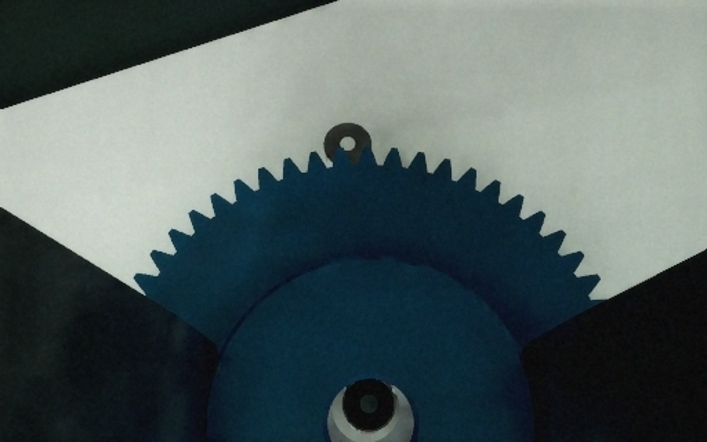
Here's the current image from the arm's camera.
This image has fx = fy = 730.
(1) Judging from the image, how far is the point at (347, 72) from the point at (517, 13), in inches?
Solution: 1.4 in.
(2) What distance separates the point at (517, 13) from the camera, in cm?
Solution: 14.5 cm.
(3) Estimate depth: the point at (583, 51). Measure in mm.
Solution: 142 mm.
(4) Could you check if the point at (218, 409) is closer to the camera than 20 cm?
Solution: Yep.
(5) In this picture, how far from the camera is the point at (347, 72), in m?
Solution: 0.141 m.
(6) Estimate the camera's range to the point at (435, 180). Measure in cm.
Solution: 8.7 cm.
